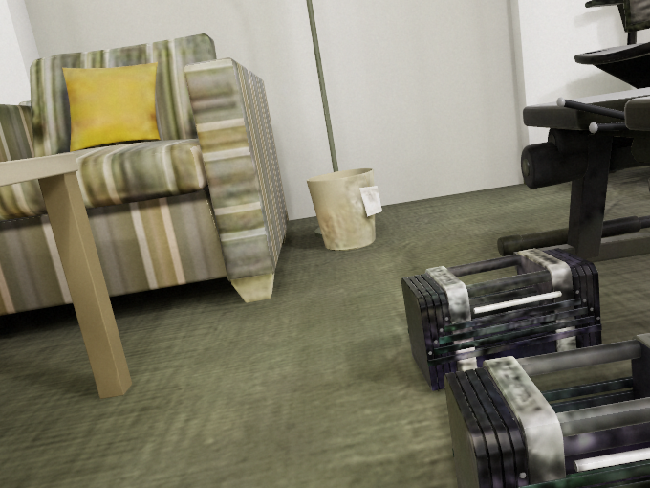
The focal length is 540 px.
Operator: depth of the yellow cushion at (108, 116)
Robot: Depth: 164 cm.
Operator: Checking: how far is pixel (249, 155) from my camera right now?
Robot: It's about 133 cm away.
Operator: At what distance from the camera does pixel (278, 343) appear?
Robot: It's 114 cm away.
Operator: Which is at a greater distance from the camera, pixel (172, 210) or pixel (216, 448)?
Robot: Pixel (172, 210) is more distant.
